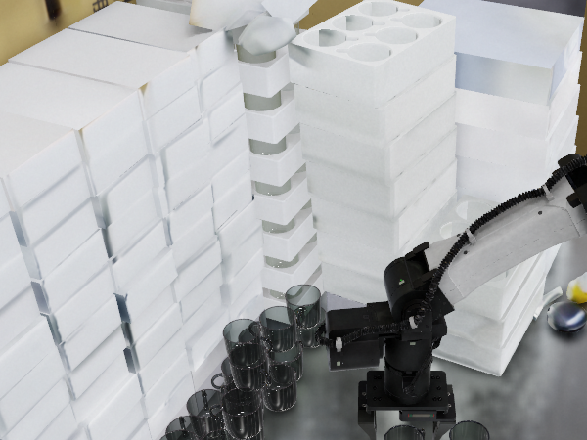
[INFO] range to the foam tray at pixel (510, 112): 1.30 m
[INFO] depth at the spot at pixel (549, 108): 1.26 m
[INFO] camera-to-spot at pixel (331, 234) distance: 1.32 m
